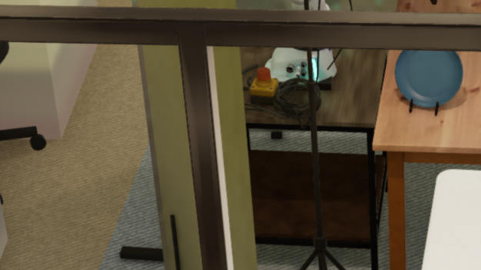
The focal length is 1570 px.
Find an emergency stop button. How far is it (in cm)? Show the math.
Pixel: (260, 89)
Endpoints: (259, 104), (269, 68)
Size in the image = √((269 − 259)² + (104 − 68)²) = 37 px
Physical size ≈ 11.4 cm
Depth = focal length × physical size ÷ size in the image = 1570 × 11.4 ÷ 37 = 483.7 cm
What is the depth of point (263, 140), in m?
5.673
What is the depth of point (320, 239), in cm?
453.9
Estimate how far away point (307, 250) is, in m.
5.099
